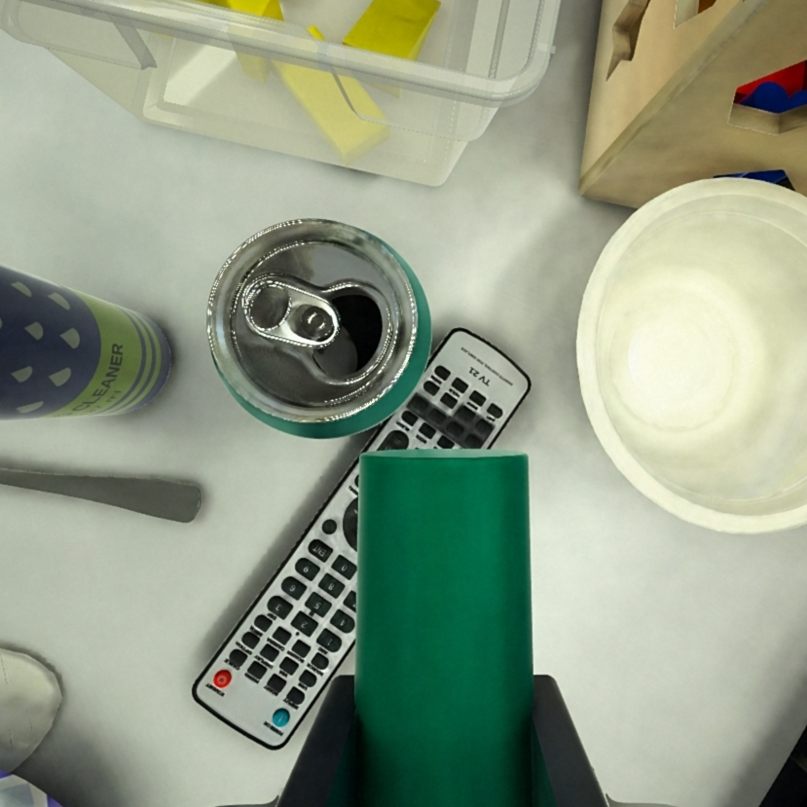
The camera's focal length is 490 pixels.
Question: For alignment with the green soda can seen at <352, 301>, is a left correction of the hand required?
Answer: Yes

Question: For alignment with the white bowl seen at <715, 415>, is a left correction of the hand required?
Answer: No

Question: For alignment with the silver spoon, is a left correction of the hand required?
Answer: Yes

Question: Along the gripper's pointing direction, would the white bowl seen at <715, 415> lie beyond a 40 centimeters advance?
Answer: No

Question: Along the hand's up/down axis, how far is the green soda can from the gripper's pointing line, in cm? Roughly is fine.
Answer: 12 centimeters up

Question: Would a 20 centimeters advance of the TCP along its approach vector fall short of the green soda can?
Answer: No

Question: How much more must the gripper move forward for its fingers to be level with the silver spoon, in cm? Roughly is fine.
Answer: 14 centimeters

